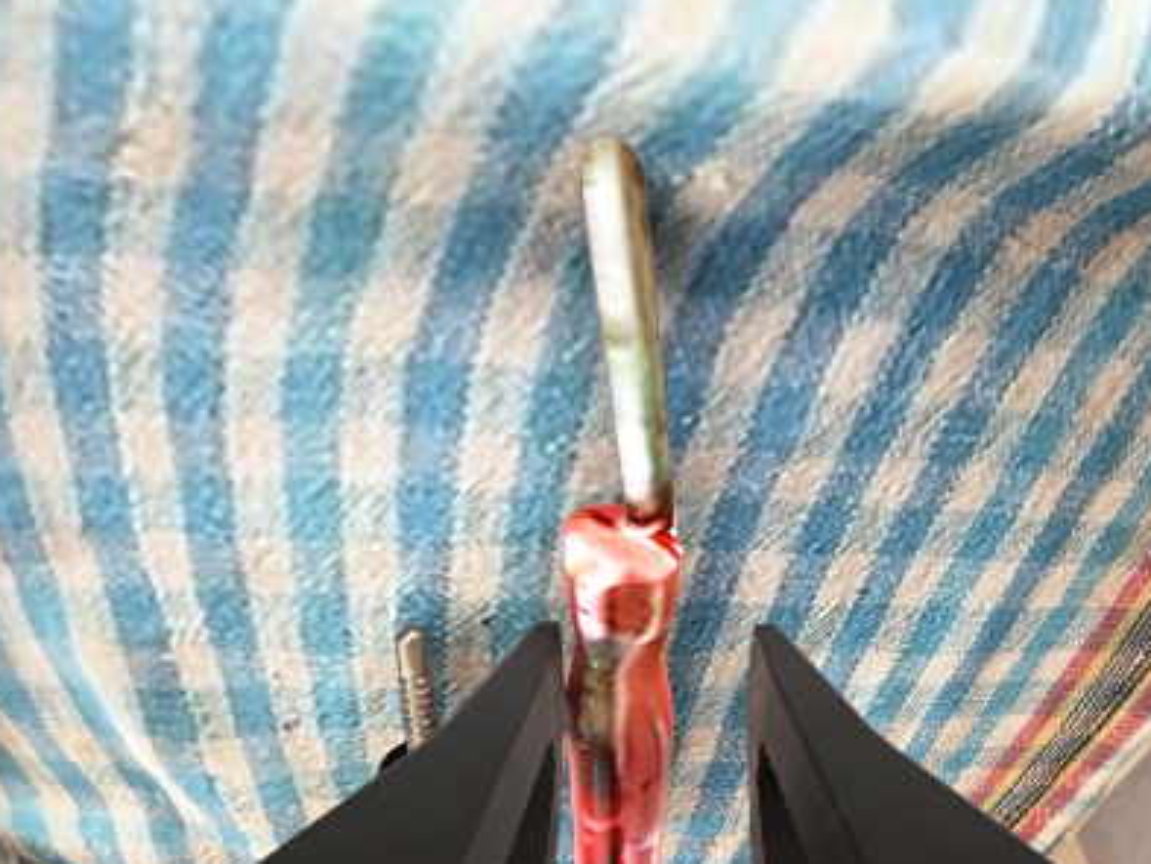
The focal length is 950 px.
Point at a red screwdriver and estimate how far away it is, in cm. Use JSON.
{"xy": [610, 616], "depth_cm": 10.0}
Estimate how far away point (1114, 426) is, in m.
0.115
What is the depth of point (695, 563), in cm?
12.0
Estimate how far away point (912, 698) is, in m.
0.152
